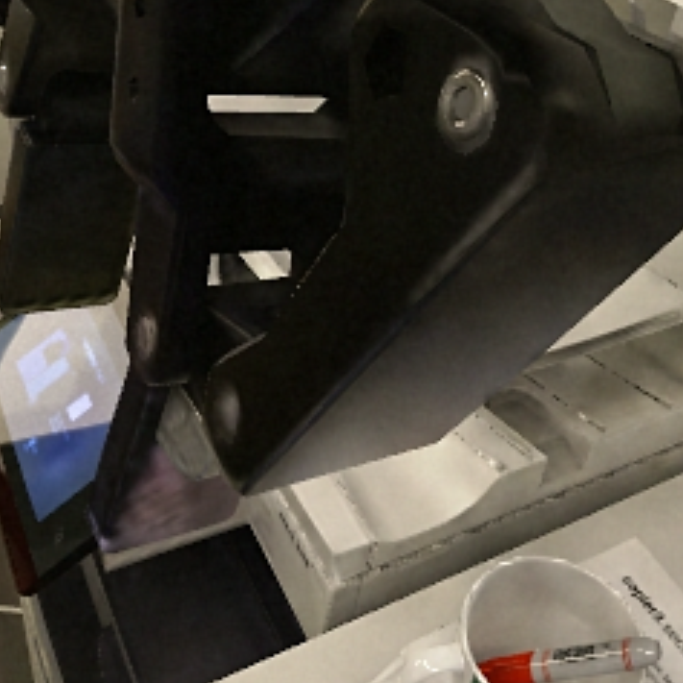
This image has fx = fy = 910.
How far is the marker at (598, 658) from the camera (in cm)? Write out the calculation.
Real size ≈ 8.8 cm
Edges: (530, 668), (662, 649)
Size in pixels = √((662 − 530)² + (668 − 649)²) = 133 px
Depth = focal length × real size ÷ size in pixels = 910 × 8.8 ÷ 133 = 60.2 cm
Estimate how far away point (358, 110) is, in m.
0.07
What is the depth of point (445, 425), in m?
0.10
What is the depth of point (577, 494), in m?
0.78
